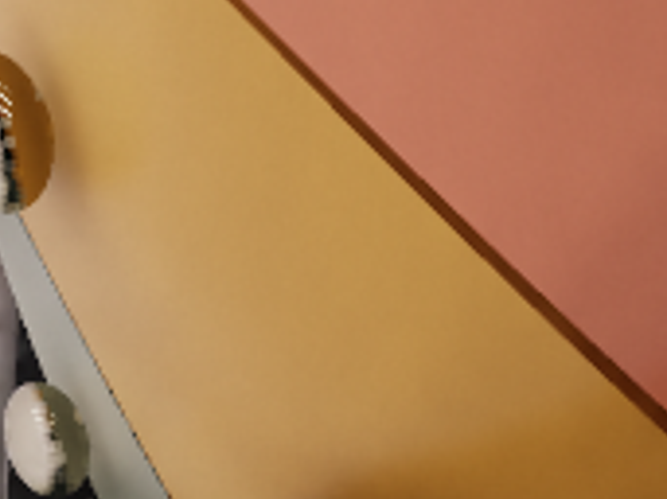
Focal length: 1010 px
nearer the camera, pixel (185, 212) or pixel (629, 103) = Pixel (629, 103).
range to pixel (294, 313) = 3.4 inches.
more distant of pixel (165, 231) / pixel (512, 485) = Pixel (165, 231).
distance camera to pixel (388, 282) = 2.8 inches.
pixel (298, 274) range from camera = 3.2 inches.
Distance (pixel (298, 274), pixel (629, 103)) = 1.5 inches.
